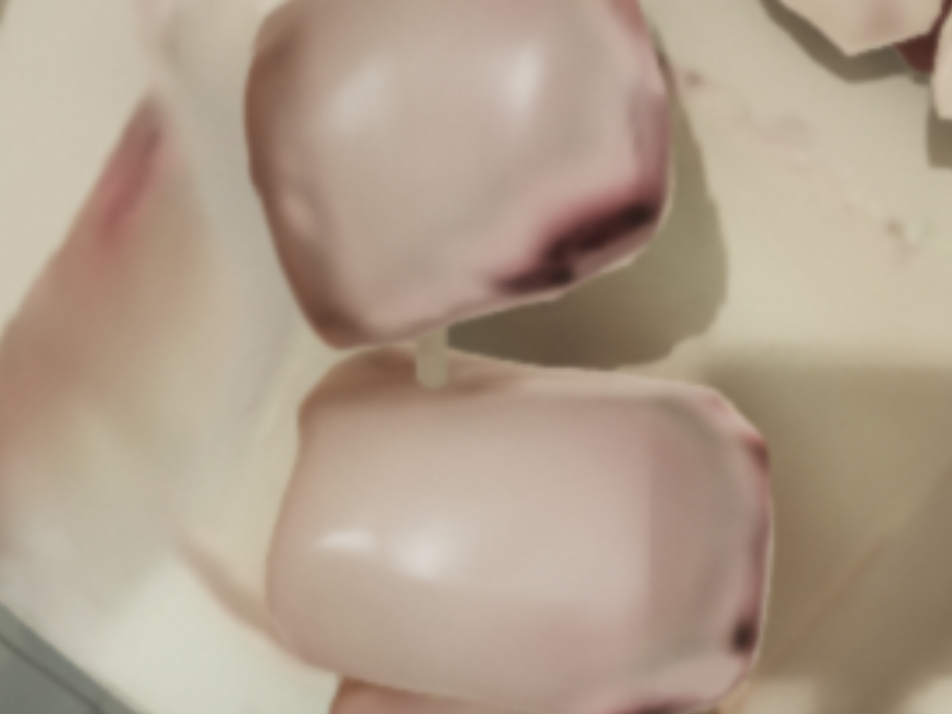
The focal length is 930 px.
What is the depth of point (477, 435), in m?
0.089
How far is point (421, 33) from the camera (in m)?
0.069
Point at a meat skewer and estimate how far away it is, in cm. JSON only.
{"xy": [540, 120], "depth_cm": 6.8}
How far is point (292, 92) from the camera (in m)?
0.072
